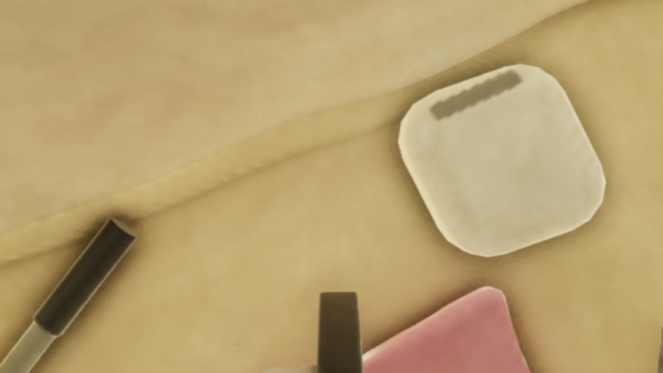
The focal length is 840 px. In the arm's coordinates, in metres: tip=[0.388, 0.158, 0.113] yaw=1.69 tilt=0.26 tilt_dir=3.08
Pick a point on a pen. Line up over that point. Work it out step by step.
Pen: pixel (117, 242)
Where the gripper would land: (470, 305)
Gap right in the picture ≈ -0.083 m
Gap up in the picture ≈ 0.014 m
Picture right, in the arm's axes = (cos(yaw), sin(yaw)) = (cos(1.69), sin(1.69)) = (-0.119, 0.993)
Picture up, in the arm's axes = (-sin(yaw), cos(yaw)) = (-0.993, -0.119)
Move = gap right * picture right + gap up * picture up = -0.083 * (-0.119, 0.993) + 0.014 * (-0.993, -0.119) = (-0.004, -0.084) m
Target = tip + move = (0.388, 0.158) + (-0.004, -0.084) = (0.384, 0.074) m
Distance to move = sqrt((-0.004)^2 + (-0.084)^2) = 0.084 m
Lined up before the move (within 0.02 m)? 0.084 >= 0.02, so no
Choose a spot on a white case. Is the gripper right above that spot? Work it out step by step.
White case: pixel (515, 149)
Where the gripper would land: (470, 305)
Gap right in the picture ≈ 0.006 m
Gap up in the picture ≈ 0.036 m
Picture right, in the arm's axes = (cos(yaw), sin(yaw)) = (cos(1.69), sin(1.69)) = (-0.119, 0.993)
Picture up, in the arm's axes = (-sin(yaw), cos(yaw)) = (-0.993, -0.119)
Move = gap right * picture right + gap up * picture up = 0.006 * (-0.119, 0.993) + 0.036 * (-0.993, -0.119) = (-0.036, 0.002) m
Target = tip + move = (0.388, 0.158) + (-0.036, 0.002) = (0.352, 0.160) m
Distance to move = sqrt((-0.036)^2 + 0.002^2) = 0.036 m
Lined up (within 0.02 m)? 0.036 >= 0.02, so no
